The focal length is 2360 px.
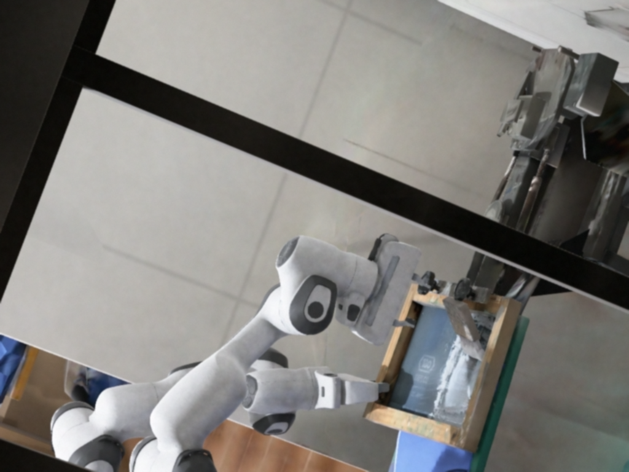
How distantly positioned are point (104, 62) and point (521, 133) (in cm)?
188.4

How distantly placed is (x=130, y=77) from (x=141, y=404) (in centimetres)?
197.1

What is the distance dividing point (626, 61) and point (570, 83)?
21.93 inches

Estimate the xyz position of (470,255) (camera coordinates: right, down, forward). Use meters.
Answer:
(0.341, 0.044, 5.165)

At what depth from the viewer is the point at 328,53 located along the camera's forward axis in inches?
198.31

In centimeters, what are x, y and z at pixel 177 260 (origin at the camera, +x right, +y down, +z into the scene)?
(-28.7, 5.1, 494.5)

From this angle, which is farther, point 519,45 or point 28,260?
point 519,45

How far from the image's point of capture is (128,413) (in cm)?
466.6

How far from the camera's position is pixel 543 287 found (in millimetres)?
4554

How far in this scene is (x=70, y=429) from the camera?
184.66 inches

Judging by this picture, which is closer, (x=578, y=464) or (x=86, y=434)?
(x=86, y=434)

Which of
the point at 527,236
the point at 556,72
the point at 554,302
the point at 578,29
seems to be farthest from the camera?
the point at 554,302

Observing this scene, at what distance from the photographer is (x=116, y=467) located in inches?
183.30

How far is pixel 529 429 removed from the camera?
5229mm

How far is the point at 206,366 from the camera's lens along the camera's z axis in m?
4.316

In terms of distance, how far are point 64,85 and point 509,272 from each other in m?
1.954

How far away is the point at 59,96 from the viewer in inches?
108.38
